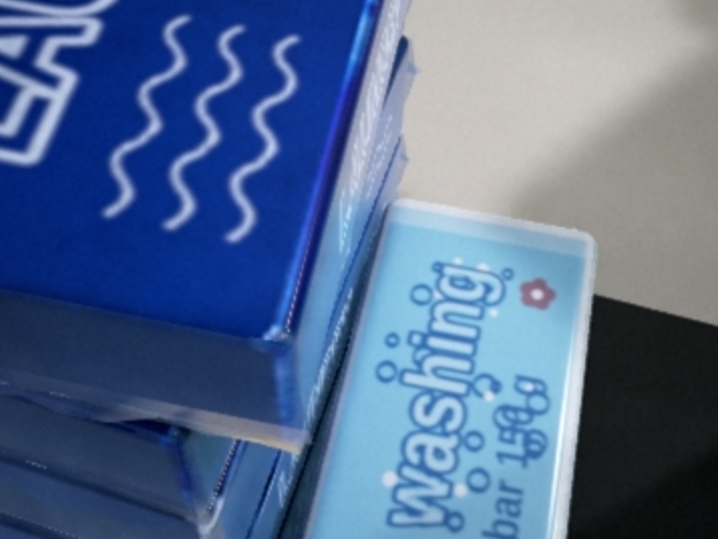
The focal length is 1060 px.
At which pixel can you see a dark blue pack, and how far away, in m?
(167, 25), 0.141 m

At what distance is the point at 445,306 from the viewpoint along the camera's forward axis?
23.0 centimetres

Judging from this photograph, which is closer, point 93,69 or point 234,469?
point 93,69

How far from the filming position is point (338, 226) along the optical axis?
5.46 inches

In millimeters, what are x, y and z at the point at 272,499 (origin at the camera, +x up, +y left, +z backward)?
(-45, 17, -207)

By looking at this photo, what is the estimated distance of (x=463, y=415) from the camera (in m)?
0.216

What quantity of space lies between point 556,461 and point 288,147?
0.108 m

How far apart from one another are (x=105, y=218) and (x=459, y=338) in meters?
0.116

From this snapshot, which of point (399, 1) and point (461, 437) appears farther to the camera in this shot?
point (461, 437)

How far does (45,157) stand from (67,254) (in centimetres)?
1.5

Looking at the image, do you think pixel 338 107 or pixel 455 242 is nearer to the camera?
pixel 338 107

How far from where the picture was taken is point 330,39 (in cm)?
14.0

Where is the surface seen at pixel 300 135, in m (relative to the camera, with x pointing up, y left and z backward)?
(0.016, 0.007, -0.131)

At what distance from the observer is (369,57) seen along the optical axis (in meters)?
0.141

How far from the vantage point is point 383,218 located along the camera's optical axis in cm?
24.6

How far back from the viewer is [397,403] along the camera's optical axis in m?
0.217

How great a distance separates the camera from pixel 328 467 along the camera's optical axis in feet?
0.688

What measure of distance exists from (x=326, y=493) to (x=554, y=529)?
44 mm
